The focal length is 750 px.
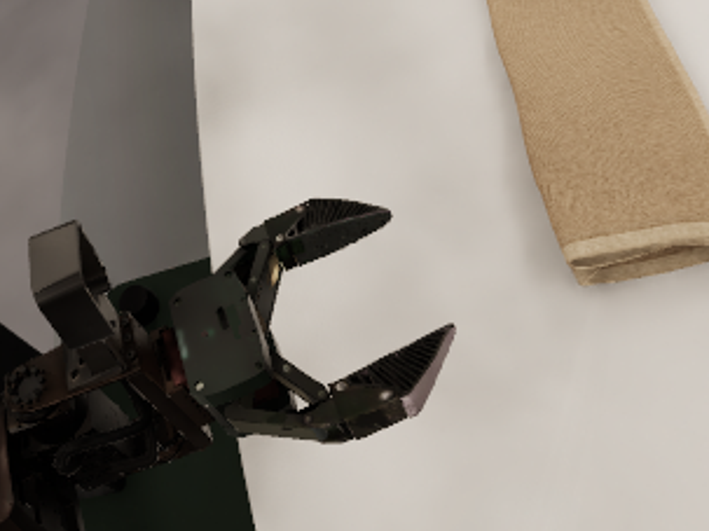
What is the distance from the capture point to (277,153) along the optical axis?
2.377ft

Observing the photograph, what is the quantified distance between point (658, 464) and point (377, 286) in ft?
0.87

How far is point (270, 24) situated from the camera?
82.7 cm

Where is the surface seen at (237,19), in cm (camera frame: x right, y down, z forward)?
(-14.4, -28.3, 84.8)

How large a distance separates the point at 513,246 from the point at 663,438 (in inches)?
7.83

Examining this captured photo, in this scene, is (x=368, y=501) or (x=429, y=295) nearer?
(x=368, y=501)

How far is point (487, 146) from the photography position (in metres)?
0.66

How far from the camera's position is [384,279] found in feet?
2.04

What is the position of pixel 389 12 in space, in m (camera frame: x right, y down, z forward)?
(0.034, -0.273, 0.784)

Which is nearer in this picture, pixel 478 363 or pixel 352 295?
pixel 478 363

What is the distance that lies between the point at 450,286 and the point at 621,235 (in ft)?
0.47

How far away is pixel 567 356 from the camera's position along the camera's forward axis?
54.6cm

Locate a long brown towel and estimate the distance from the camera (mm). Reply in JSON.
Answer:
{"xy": [565, 33], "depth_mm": 672}

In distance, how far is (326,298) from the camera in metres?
0.63

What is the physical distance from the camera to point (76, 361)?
397mm

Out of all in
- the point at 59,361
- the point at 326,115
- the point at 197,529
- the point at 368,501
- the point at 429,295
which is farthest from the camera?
the point at 197,529

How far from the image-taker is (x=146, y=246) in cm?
176.4

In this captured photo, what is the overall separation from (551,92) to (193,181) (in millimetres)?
1327
